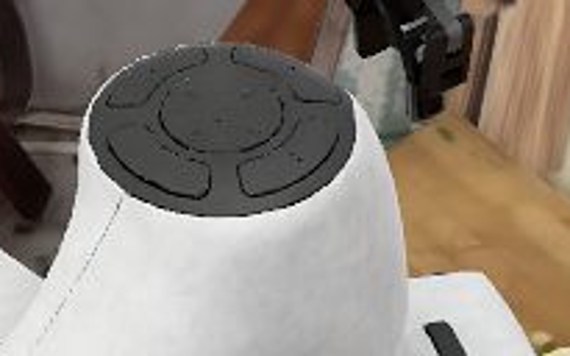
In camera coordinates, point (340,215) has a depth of 40 cm.
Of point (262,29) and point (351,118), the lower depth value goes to point (351,118).
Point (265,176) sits 40 cm from the camera.
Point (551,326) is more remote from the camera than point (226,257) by 53 cm.
